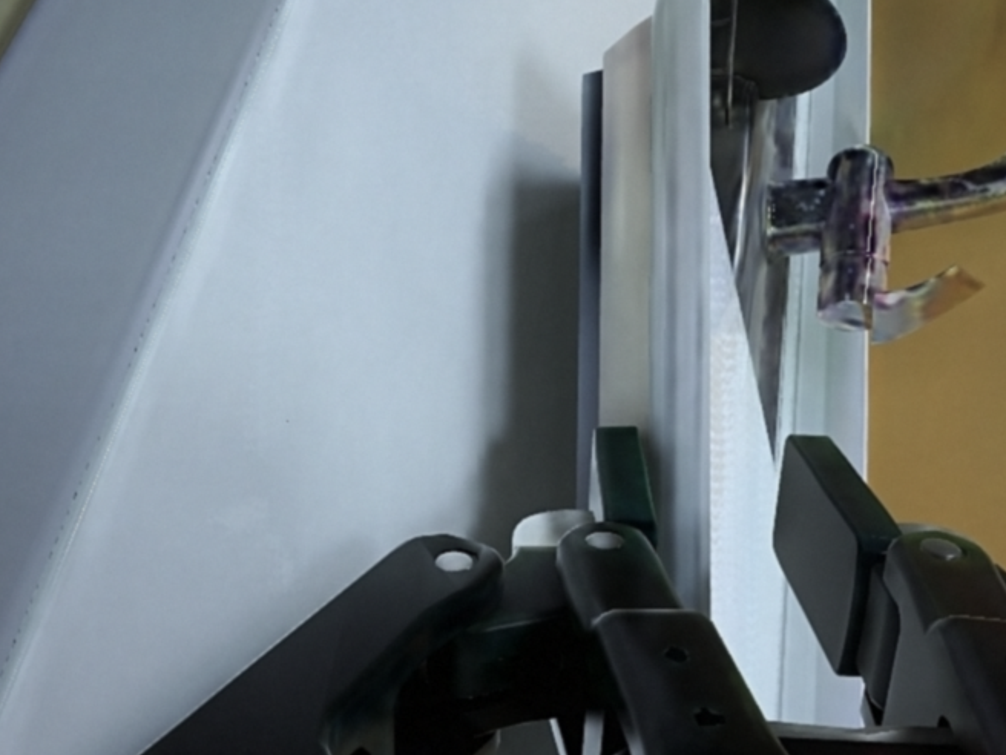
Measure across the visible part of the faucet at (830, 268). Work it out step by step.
True size ~ 11.7 cm
Opposite edges: (830, 161), (830, 328)
Apparent size = 328 - 161 = 167 px
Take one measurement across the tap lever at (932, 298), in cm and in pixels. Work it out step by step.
True size ~ 6.6 cm
Opposite edges: (872, 321), (981, 281)
Apparent size = sqrt((981 - 872)**2 + (321 - 281)**2) = 116 px
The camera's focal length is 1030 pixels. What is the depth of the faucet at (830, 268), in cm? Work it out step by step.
Distance from the camera = focal length * true size / apparent size = 1030 * 11.7 / 167 = 72.2 cm
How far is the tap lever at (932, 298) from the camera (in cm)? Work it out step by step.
Distance from the camera = focal length * true size / apparent size = 1030 * 6.6 / 116 = 58.6 cm
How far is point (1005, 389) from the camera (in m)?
0.728
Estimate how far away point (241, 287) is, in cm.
11.5
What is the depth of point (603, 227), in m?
0.174
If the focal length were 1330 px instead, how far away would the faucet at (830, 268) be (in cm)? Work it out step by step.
Distance from the camera = focal length * true size / apparent size = 1330 * 11.7 / 167 = 93.2 cm
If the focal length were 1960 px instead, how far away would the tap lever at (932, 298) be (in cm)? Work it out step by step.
Distance from the camera = focal length * true size / apparent size = 1960 * 6.6 / 116 = 111.5 cm
